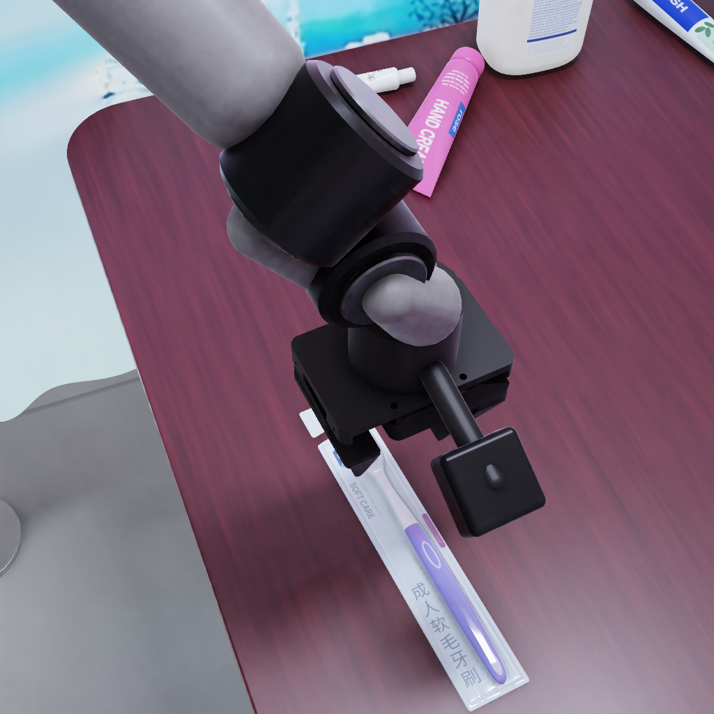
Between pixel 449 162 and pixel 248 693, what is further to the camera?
pixel 449 162

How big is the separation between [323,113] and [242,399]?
373 millimetres

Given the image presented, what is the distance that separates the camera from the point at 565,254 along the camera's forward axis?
84.3 cm

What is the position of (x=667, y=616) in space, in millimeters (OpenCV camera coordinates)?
(185, 154, 674)

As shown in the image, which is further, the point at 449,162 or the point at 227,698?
the point at 227,698

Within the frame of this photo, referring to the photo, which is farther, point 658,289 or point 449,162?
point 449,162

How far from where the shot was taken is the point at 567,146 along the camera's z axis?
35.91 inches

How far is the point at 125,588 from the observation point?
1.478 m

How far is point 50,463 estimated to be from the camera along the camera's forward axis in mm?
1588

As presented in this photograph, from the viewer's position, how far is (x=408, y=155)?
17.20 inches

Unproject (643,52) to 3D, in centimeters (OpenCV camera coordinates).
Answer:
(24.9, -26.4, 98.3)

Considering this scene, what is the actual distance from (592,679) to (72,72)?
0.634 metres

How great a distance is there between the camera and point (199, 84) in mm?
422

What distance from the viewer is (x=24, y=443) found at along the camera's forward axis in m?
1.607

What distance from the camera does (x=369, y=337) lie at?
545 mm

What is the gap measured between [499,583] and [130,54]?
39.8 centimetres

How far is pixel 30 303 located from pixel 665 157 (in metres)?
0.628
